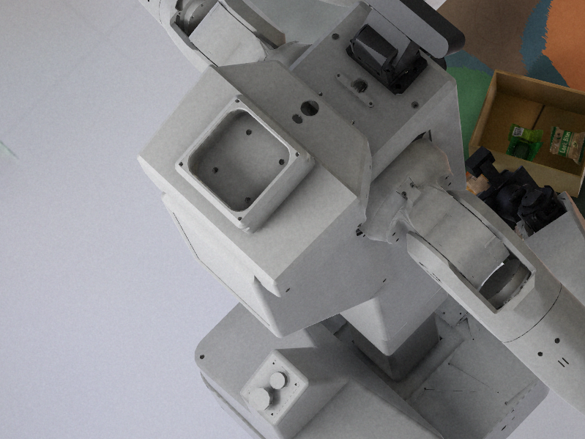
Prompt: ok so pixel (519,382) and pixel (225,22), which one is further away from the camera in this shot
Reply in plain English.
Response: That's pixel (519,382).

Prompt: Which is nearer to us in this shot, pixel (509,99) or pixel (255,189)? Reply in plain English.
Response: Pixel (255,189), I think.

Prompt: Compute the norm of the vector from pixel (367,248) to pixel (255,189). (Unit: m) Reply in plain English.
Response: Looks like 0.36m.

